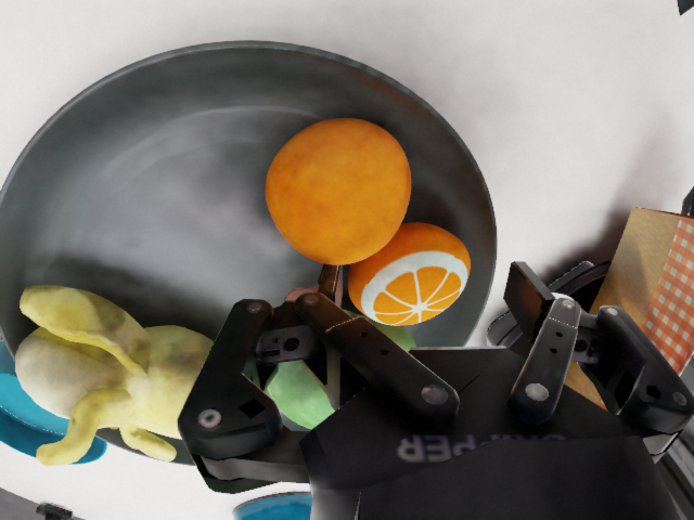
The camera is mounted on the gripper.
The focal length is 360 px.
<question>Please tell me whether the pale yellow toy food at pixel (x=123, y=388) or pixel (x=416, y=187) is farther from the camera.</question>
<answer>Pixel (x=416, y=187) lies farther out.</answer>
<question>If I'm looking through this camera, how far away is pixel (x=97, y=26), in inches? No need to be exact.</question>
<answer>It's about 4 inches away.</answer>
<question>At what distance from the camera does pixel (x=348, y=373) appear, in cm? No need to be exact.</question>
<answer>Around 10 centimeters.</answer>
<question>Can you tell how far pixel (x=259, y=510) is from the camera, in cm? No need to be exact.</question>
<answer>Roughly 33 centimeters from the viewpoint.</answer>
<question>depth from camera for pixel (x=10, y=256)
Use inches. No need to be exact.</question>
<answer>Estimated at 4 inches.</answer>
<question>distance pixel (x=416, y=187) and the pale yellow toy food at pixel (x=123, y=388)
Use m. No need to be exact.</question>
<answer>Roughly 0.16 meters.</answer>
